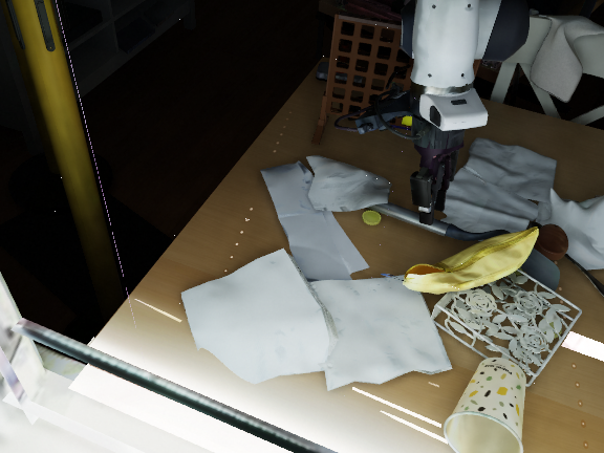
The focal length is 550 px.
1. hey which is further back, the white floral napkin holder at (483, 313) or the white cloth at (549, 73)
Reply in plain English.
When the white floral napkin holder at (483, 313) and the white cloth at (549, 73) are compared by camera distance, the farther is the white cloth.
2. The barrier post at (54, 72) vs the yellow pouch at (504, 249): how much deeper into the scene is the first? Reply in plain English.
From the viewpoint, the barrier post at (54, 72) is farther than the yellow pouch at (504, 249) by approximately 16.0 centimeters.
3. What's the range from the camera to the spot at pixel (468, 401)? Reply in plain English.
From where the picture was taken, the spot at pixel (468, 401) is about 64.2 centimeters away.
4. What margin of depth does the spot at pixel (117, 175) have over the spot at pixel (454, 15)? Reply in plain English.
Seen from the camera, the spot at pixel (117, 175) lies further off than the spot at pixel (454, 15) by about 140.4 centimeters.
